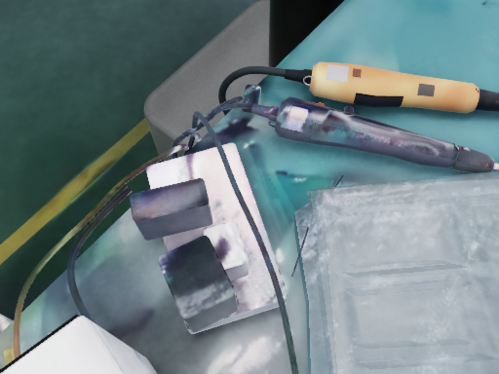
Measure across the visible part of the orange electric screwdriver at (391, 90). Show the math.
Physical size ≈ 3.9 cm
Endpoints: (389, 107), (394, 72)
Apparent size = √((394 − 389)² + (107 − 72)²) = 35 px
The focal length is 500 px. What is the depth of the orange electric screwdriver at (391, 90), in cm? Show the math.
Depth = focal length × physical size ÷ apparent size = 500 × 3.9 ÷ 35 = 55.7 cm
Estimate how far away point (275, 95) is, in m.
0.58
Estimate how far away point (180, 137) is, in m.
0.55
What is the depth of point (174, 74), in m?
1.18
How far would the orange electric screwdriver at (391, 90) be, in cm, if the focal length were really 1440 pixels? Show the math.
Depth = focal length × physical size ÷ apparent size = 1440 × 3.9 ÷ 35 = 160.5 cm
